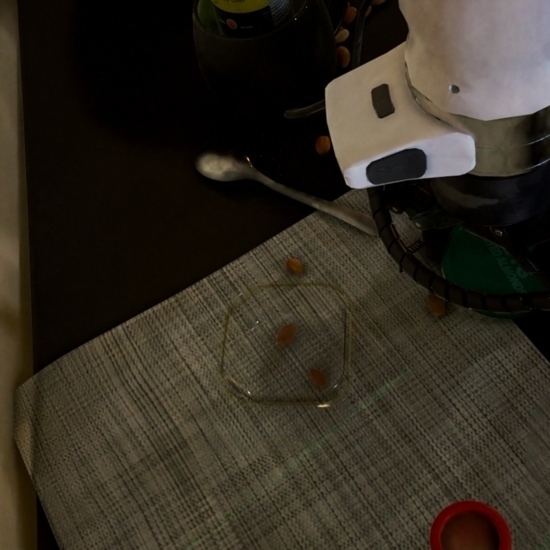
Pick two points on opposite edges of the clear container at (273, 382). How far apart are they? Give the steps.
Real span ~ 8.8 cm
Opposite edges: (220, 344), (355, 344)
Span in pixels = 355 - 220 = 135 px
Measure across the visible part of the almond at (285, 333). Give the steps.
Real span ~ 1.7 cm
Opposite edges: (277, 342), (295, 324)
Span in pixels = sqrt((295 - 277)**2 + (342 - 324)**2) = 25 px
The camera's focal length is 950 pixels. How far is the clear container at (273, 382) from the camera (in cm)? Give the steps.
Distance = focal length * real span / span in pixels = 950 * 8.8 / 135 = 61.9 cm
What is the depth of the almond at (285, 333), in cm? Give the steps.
Distance = focal length * real span / span in pixels = 950 * 1.7 / 25 = 64.6 cm
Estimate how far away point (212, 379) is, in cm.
65.5
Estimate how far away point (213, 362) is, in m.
0.662
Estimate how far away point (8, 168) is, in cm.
77.9
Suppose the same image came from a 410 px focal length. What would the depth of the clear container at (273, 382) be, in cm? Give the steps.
Distance = focal length * real span / span in pixels = 410 * 8.8 / 135 = 26.7 cm
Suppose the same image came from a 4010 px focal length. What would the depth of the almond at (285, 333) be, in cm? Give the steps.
Distance = focal length * real span / span in pixels = 4010 * 1.7 / 25 = 272.7 cm
